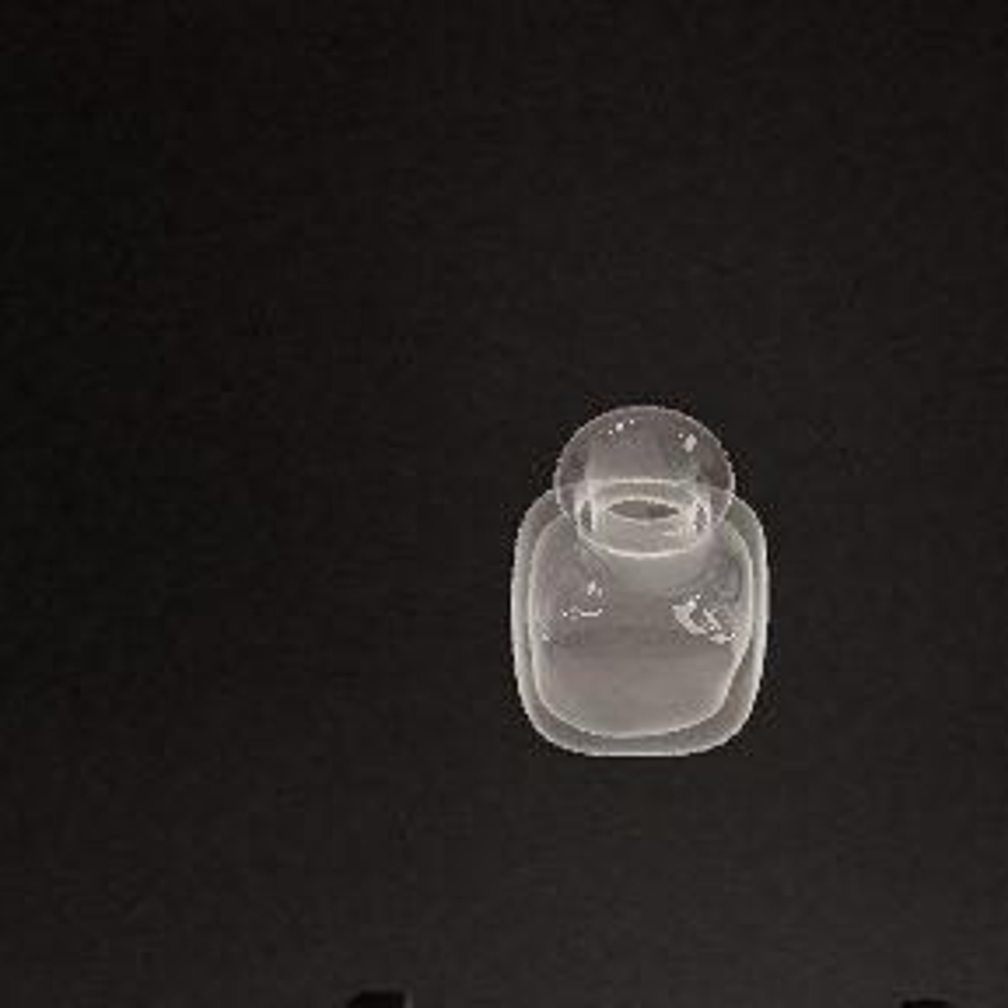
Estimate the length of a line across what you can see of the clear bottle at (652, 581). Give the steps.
True size ~ 1.6 cm
Opposite edges: (511, 581), (765, 581)
Size in pixels = 765 - 511 = 254 px
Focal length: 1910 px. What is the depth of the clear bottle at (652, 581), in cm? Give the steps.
Depth = focal length * true size / size in pixels = 1910 * 1.6 / 254 = 12.0 cm
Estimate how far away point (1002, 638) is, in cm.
14.1
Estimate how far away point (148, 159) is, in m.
0.102
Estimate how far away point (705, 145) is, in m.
0.101
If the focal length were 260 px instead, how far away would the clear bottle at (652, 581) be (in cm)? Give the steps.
Depth = focal length * true size / size in pixels = 260 * 1.6 / 254 = 1.6 cm
